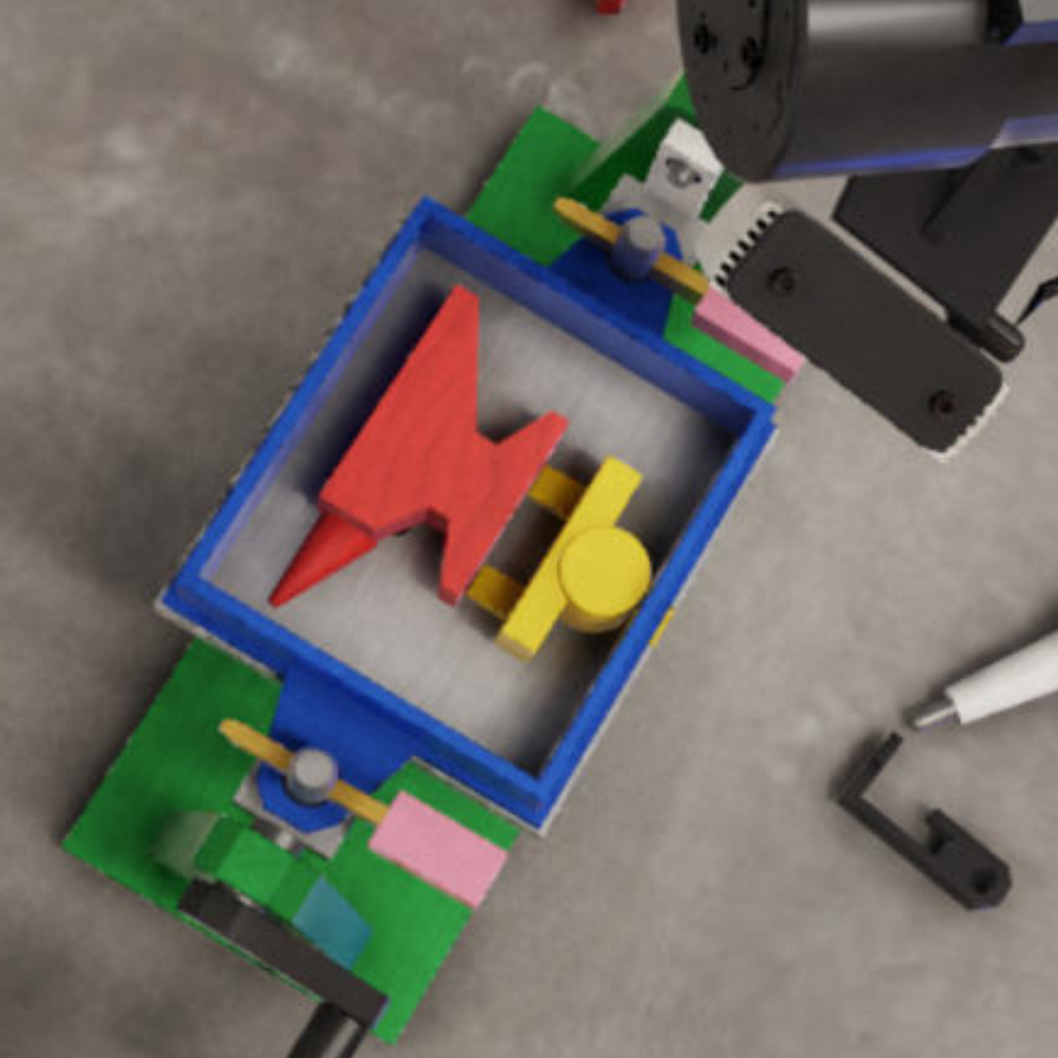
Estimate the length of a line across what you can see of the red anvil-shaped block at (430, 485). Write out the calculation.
Actual size ~ 4.3 cm
Endpoints: (355, 438), (503, 532)
Size in the image = sqrt((503 - 355)**2 + (532 - 438)**2) = 175 px
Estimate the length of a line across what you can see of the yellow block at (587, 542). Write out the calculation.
Actual size ~ 5.5 cm
Endpoints: (515, 658), (633, 469)
Size in the image = sqrt((633 - 515)**2 + (658 - 469)**2) = 223 px
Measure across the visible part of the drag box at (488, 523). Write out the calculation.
Actual size ~ 10.4 cm
Endpoints: (287, 405), (659, 624)
Size in the image = sqrt((659 - 287)**2 + (624 - 405)**2) = 432 px
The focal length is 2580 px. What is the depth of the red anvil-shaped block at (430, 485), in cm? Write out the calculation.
Depth = focal length * actual size / size in the image = 2580 * 4.3 / 175 = 63.4 cm
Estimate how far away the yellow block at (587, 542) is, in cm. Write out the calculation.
Depth = focal length * actual size / size in the image = 2580 * 5.5 / 223 = 63.6 cm
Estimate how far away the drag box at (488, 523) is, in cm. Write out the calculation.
Depth = focal length * actual size / size in the image = 2580 * 10.4 / 432 = 62.1 cm
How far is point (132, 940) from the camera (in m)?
0.70
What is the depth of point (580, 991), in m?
0.71
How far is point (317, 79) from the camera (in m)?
0.76
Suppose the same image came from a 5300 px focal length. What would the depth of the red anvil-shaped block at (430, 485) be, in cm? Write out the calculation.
Depth = focal length * actual size / size in the image = 5300 * 4.3 / 175 = 130.2 cm
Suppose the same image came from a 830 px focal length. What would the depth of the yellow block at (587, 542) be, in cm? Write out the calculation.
Depth = focal length * actual size / size in the image = 830 * 5.5 / 223 = 20.5 cm
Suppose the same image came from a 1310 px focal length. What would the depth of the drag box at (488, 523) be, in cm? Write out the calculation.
Depth = focal length * actual size / size in the image = 1310 * 10.4 / 432 = 31.5 cm
